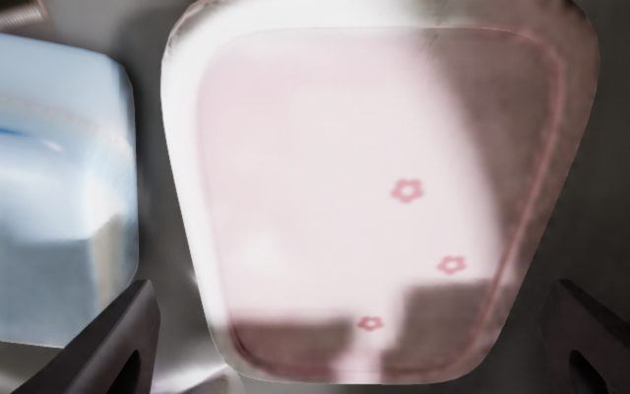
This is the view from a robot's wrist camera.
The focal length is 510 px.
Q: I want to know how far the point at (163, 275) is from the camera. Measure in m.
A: about 0.201 m
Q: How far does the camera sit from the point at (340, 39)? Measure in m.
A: about 0.077 m
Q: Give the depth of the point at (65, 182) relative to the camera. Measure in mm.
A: about 122 mm
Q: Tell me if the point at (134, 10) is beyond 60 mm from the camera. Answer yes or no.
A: yes
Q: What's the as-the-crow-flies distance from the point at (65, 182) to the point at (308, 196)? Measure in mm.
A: about 64 mm
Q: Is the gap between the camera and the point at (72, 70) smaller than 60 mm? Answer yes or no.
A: no
